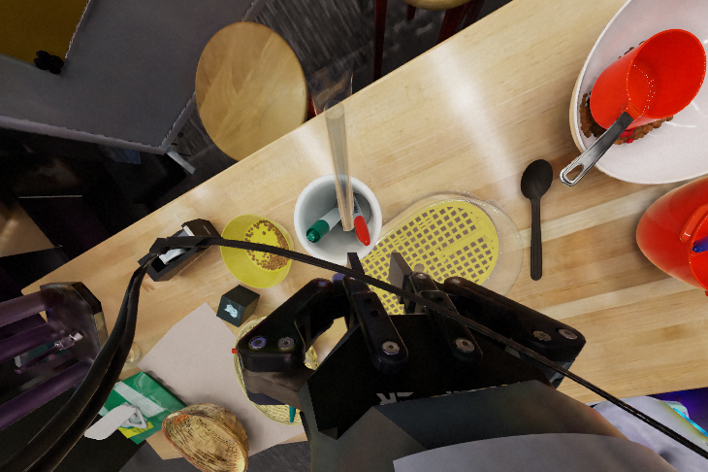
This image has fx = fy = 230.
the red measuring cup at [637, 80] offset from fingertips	right: 0.293 m, then up: 0.148 m, then forward: 0.123 m
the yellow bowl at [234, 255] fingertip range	0.299 m
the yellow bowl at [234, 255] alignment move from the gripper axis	left: 0.197 m, then down: 0.075 m
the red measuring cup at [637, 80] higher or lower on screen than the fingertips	higher
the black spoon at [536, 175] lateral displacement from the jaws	right: 0.238 m
